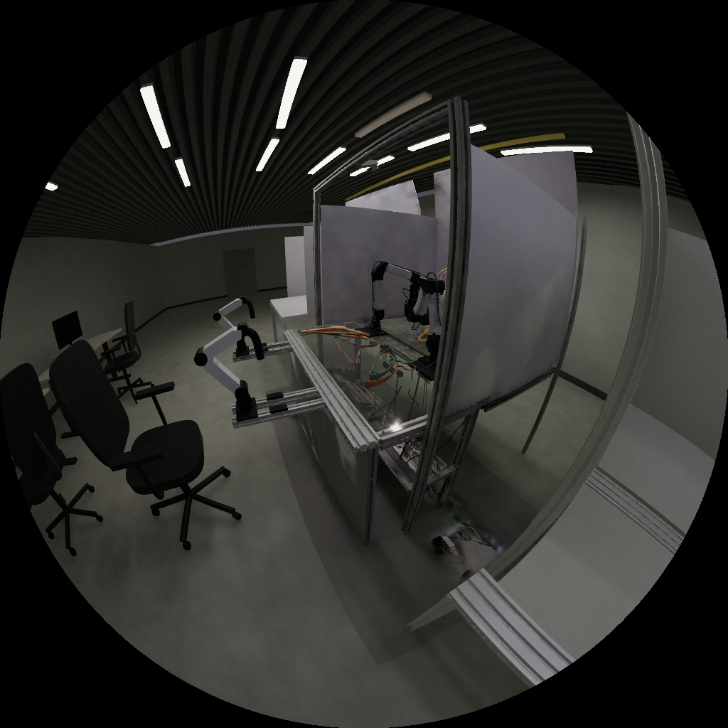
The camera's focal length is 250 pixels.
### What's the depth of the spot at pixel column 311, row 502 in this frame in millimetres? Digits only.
1287

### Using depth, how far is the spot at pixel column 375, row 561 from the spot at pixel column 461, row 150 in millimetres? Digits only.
1579

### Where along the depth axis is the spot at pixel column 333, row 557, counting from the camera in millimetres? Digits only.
971

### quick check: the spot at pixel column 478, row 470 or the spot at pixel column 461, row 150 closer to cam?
spot at pixel column 461, row 150

